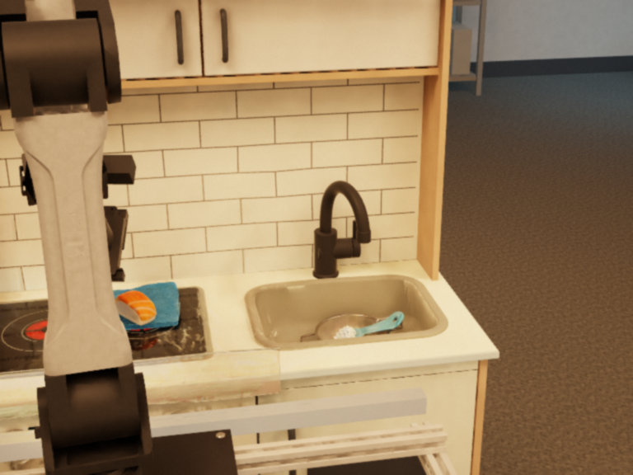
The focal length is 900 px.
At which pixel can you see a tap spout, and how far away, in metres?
(327,212), 1.216 metres

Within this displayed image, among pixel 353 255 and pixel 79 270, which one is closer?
pixel 79 270

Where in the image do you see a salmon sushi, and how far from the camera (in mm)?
(144, 313), 1094 mm

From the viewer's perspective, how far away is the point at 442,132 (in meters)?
1.161

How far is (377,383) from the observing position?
105.5 cm

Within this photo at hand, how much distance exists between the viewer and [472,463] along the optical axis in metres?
1.125

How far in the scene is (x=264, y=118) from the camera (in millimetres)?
1190

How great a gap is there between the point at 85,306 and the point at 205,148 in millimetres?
547

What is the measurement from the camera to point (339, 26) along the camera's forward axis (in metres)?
1.100

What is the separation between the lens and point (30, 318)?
3.715ft

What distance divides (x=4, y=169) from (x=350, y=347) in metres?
0.498

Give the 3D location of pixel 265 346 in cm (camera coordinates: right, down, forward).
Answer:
(-6.0, 13.0, 106.8)

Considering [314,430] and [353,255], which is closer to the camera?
[314,430]

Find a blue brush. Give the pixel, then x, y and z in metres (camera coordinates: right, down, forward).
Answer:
(354,331), at (0.050, 0.124, 1.180)

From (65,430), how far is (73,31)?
0.295m

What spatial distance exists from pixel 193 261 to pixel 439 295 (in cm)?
34.1

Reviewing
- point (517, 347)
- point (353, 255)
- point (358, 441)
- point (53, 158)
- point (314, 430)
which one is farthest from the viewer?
point (517, 347)

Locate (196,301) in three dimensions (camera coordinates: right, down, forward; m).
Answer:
(-0.157, 0.083, 1.176)

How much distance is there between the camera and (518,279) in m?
2.852

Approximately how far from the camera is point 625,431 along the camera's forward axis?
6.828ft
